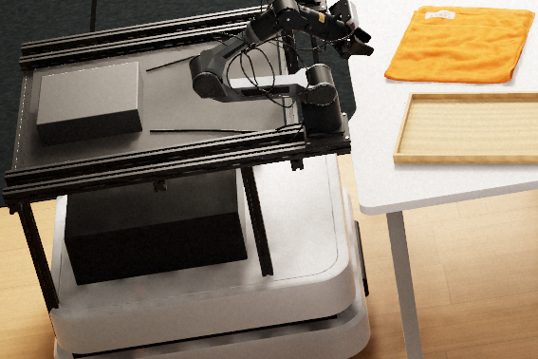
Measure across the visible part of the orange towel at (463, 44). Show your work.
True size ≈ 33.2 cm
Endpoints: (400, 42), (523, 47)
Size in the image = sqrt((523 - 400)^2 + (47 - 42)^2) = 123 px
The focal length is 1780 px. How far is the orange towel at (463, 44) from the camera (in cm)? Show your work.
Depth = focal length * true size / size in the image = 1780 * 33.2 / 123 = 480.5 cm
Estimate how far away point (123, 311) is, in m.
4.62
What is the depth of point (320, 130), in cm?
432.1
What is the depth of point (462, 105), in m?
4.44
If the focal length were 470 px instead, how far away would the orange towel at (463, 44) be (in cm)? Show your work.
Depth = focal length * true size / size in the image = 470 * 33.2 / 123 = 126.9 cm
